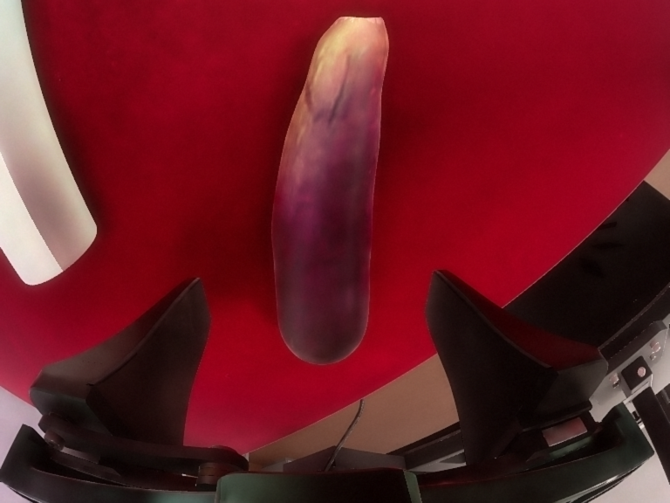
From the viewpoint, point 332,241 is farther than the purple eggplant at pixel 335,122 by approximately 1 inch.
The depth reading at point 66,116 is 4 inches.
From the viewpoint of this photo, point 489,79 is 4 inches away.
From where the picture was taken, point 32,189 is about 3 inches away.
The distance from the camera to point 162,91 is 4 inches.
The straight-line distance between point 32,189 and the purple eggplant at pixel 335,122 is 5 inches.
